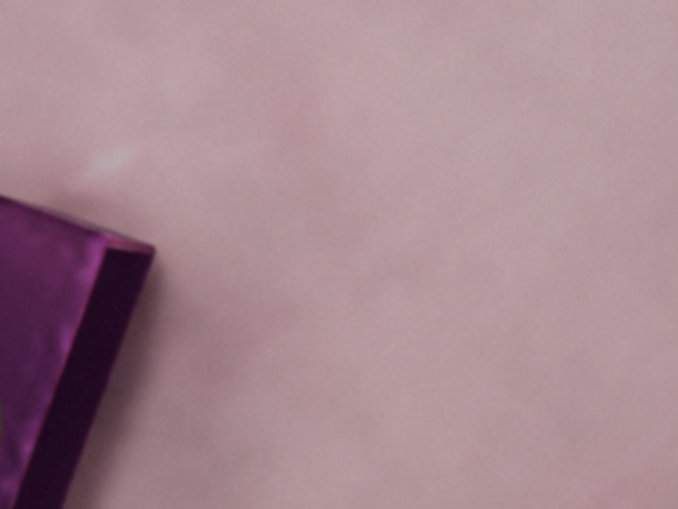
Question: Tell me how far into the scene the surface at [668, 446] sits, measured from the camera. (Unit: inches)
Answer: Roughly 6.3 inches.

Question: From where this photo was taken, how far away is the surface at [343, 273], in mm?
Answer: Somewhere near 163 millimetres.

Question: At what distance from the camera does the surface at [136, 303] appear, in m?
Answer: Close to 0.163 metres.

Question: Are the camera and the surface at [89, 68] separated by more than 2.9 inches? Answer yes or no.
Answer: yes

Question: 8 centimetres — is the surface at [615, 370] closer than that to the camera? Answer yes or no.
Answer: no

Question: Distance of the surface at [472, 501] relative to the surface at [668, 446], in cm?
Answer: Around 3.1 centimetres.

